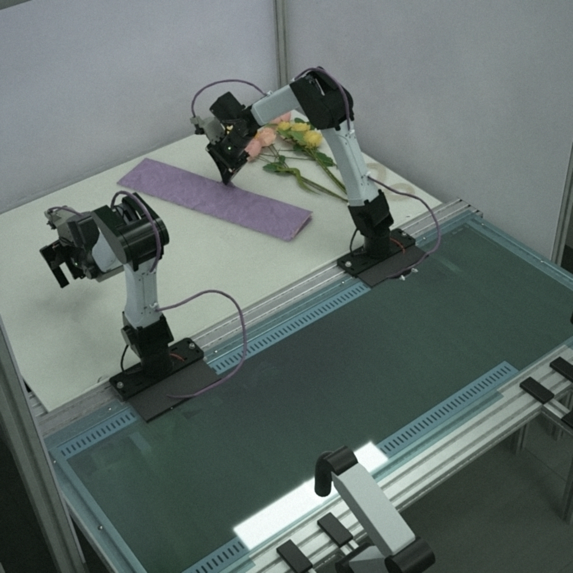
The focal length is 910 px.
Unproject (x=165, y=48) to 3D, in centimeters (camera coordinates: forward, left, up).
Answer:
(247.0, 32.9, 64.6)

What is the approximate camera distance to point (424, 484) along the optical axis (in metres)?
1.675

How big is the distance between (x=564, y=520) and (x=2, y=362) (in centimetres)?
174.0

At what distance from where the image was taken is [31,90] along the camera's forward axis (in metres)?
2.294

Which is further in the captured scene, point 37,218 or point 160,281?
point 37,218

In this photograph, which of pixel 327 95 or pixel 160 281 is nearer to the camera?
pixel 327 95

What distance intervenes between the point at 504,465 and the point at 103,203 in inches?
53.39

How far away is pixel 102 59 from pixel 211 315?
0.793 metres

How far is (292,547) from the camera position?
1.575 metres

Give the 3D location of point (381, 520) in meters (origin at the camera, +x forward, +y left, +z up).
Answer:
(1.295, -0.136, -0.333)

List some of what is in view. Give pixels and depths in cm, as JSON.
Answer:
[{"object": "purple wrapping paper", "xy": [276, 219], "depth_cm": 228.9}, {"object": "flower spray", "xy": [251, 148], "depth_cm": 248.9}]

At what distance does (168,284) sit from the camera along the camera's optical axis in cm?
214.0

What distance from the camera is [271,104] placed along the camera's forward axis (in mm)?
2110

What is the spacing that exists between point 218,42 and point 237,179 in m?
0.419

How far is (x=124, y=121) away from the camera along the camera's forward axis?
251.2cm

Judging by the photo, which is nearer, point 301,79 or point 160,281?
point 301,79

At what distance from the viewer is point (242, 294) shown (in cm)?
210.0

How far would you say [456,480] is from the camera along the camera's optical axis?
2.602m
